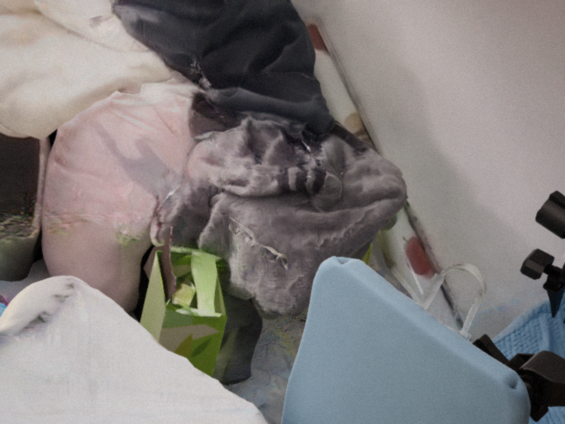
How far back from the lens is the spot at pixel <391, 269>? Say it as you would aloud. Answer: Three hundred thirty-three centimetres
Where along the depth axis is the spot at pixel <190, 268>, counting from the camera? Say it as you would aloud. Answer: Three hundred fifteen centimetres
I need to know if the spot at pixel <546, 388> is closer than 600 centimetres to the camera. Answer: Yep
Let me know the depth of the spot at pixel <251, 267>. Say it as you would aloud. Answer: Three hundred eleven centimetres
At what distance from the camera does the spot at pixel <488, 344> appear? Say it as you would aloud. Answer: Two hundred forty-three centimetres
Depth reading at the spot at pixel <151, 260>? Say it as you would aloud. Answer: Three hundred nineteen centimetres
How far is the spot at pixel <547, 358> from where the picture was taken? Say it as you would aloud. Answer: Two hundred thirty-nine centimetres
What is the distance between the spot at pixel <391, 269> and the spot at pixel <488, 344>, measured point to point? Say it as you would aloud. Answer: Ninety centimetres
